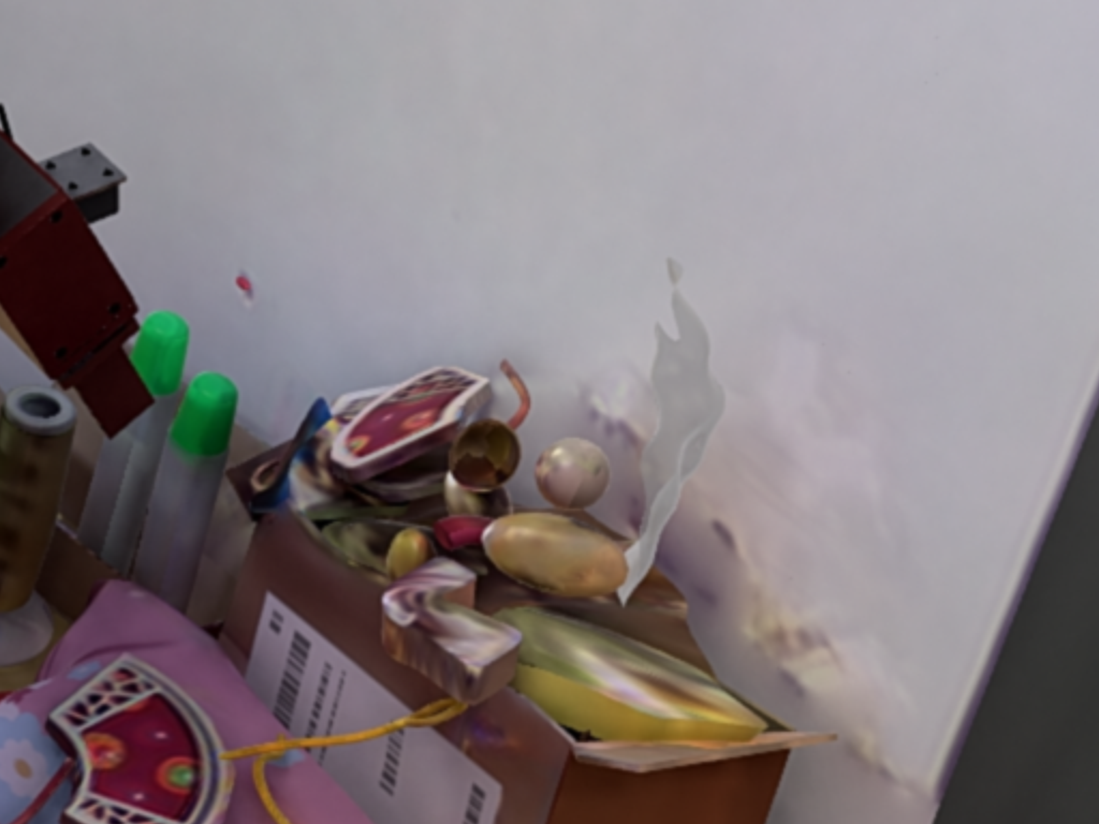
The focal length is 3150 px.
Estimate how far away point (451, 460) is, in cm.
121.5
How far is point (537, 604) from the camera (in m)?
1.230
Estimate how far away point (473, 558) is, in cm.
123.9
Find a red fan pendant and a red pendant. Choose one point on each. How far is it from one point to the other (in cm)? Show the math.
Red fan pendant: pixel (153, 762), depth ~ 118.2 cm
Red pendant: pixel (378, 447), depth ~ 125.1 cm
Difference across the image ~ 13.6 cm
Depth difference = 125.1 - 118.2 = 6.9 cm
Distance = sqrt(difference across the image**2 + depth difference**2) = sqrt(13.6**2 + 6.9**2) = 15.3 cm
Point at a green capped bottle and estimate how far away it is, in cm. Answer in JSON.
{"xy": [183, 475], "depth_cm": 132.1}
